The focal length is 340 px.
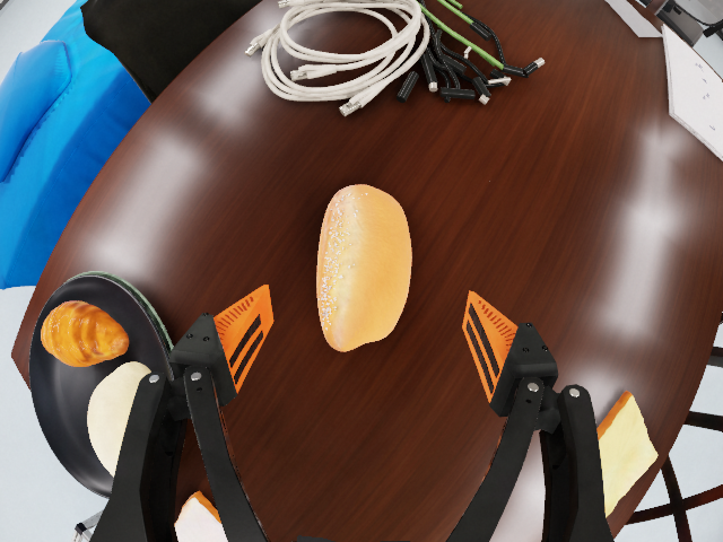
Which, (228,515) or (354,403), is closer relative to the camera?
(228,515)

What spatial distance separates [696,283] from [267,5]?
0.70 m

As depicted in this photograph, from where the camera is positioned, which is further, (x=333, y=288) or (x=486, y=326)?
(x=333, y=288)

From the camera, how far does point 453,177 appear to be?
1.047 feet

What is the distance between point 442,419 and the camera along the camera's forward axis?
0.923 feet

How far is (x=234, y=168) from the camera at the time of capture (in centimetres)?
33.0

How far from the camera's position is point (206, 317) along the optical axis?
15.5 centimetres

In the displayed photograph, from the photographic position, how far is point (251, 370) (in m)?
0.29

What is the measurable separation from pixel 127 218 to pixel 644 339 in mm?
602

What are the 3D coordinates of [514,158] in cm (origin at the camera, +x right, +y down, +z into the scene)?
(16.1, -11.8, 32.1)

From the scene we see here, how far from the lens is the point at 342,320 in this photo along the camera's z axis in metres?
0.23

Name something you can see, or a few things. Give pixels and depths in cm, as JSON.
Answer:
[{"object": "coiled white cable", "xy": [364, 88], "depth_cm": 33.2}, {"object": "orange croissant", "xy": [75, 342], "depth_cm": 24.5}, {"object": "dining chair", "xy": [671, 487], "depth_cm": 35.8}, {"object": "orange bread roll", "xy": [365, 290], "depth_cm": 23.7}, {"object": "white rectangular slab", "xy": [699, 99], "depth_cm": 32.8}]

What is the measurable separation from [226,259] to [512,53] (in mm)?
423

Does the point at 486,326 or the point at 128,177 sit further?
the point at 128,177

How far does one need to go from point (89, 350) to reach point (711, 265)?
0.75m

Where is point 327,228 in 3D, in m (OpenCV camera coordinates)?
(-0.027, -0.033, 0.263)

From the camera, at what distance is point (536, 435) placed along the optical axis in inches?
10.77

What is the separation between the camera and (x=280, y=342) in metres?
0.30
